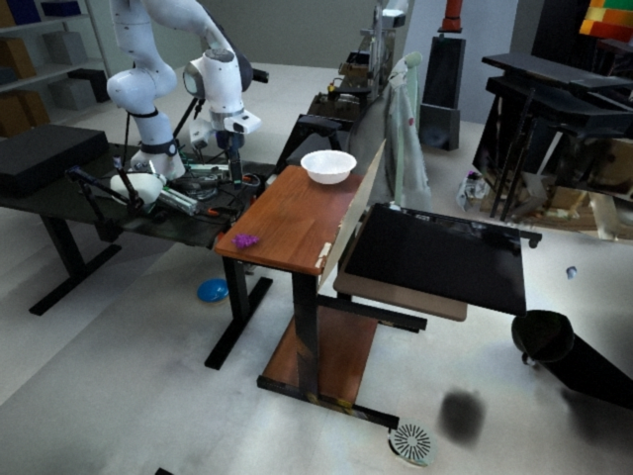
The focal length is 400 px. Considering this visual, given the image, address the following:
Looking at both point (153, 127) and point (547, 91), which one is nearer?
point (153, 127)

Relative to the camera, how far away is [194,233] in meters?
1.313

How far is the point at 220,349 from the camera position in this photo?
1.740m

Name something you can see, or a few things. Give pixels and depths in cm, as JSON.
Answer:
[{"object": "white bowl", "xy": [331, 169], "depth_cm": 156.0}, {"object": "thin beige panel", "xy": [342, 237], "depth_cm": 117.5}, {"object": "blue disc", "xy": [208, 295], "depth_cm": 202.5}]

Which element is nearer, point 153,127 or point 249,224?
point 249,224

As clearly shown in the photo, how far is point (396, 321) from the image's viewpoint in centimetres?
115.1

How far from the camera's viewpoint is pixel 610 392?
5.036 ft

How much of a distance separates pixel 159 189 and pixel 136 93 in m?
0.311

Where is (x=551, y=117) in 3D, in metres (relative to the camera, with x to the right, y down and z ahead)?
(1.192, -0.610, 2.005)

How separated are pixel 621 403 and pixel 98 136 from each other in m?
2.454

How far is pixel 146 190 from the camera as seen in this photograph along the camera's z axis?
1.293 m

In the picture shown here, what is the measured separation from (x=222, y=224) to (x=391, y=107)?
1.049 metres

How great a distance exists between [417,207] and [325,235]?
1.181 meters

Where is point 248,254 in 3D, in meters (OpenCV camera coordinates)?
(-0.196, 0.050, 1.144)

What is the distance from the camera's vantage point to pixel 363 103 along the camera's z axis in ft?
7.966

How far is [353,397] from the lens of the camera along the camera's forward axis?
1.530m

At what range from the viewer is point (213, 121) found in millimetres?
995

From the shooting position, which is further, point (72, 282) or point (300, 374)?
point (72, 282)
